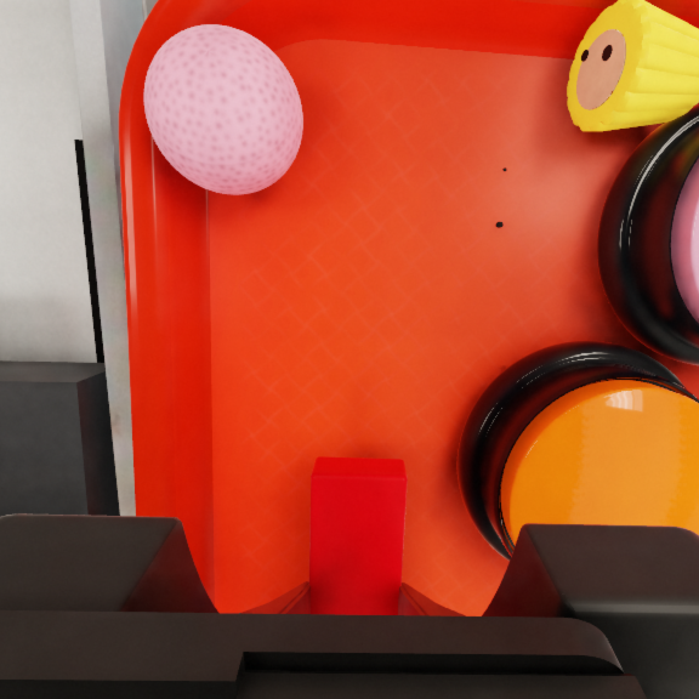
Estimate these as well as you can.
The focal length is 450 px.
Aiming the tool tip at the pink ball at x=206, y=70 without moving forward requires 3.0 cm left and 14.8 cm up.
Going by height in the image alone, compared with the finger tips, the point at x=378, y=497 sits higher.
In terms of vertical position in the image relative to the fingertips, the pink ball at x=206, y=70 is further up.
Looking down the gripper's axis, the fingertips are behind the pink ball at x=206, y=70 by 1.3 cm.
